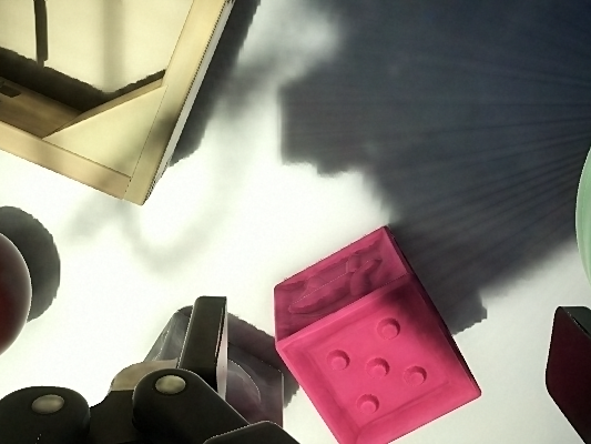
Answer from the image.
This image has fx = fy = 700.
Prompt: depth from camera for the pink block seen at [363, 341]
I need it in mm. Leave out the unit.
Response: 243

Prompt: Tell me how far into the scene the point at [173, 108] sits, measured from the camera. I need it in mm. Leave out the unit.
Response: 214

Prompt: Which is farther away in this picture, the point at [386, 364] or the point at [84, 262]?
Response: point at [84, 262]

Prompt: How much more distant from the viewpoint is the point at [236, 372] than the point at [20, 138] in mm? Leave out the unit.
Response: 62

